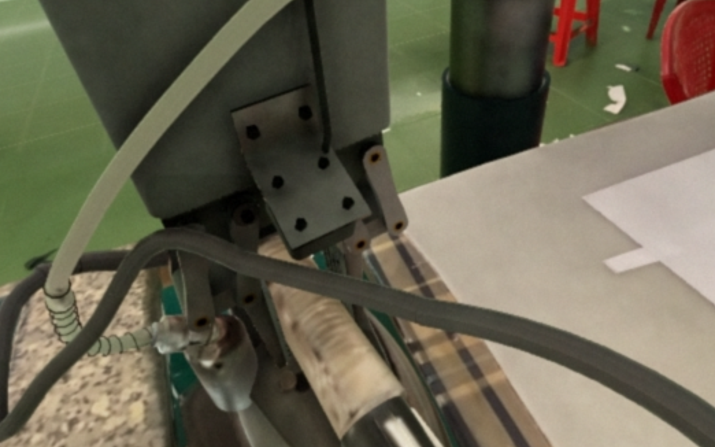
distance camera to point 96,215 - 13.7cm
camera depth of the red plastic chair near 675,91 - 109.5cm
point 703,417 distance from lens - 8.5cm
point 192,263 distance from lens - 17.5cm
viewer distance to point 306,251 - 15.3cm
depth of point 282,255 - 25.6cm
